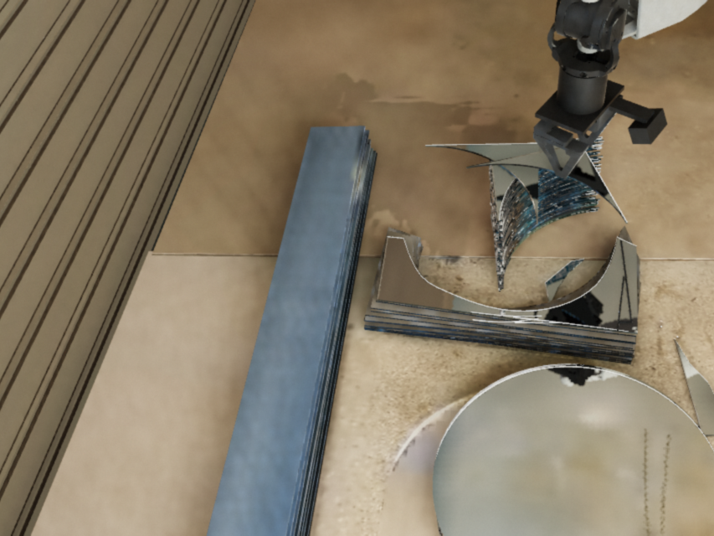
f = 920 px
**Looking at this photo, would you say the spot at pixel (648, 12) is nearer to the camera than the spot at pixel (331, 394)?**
Yes

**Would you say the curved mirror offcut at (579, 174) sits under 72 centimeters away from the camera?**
No

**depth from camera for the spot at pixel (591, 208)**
135 centimeters

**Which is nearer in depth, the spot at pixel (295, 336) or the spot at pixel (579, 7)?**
The spot at pixel (579, 7)

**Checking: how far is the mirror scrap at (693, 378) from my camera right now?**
113 centimeters

